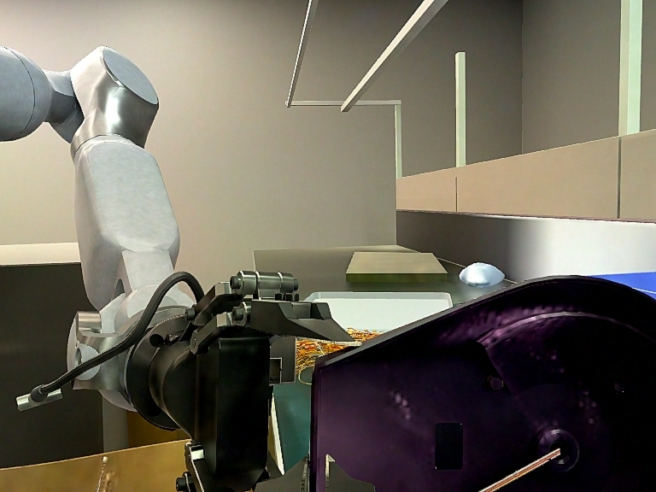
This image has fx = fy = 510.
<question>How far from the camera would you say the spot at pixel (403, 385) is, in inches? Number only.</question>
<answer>6.8</answer>
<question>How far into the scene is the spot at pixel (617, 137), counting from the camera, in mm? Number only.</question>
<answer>1159</answer>
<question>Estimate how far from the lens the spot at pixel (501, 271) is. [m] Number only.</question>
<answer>1.755</answer>
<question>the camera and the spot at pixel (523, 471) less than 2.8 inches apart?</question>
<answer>no</answer>
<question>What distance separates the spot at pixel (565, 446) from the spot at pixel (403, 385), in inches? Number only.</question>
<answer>2.2</answer>
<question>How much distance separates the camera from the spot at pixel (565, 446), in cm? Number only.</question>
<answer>17.1</answer>
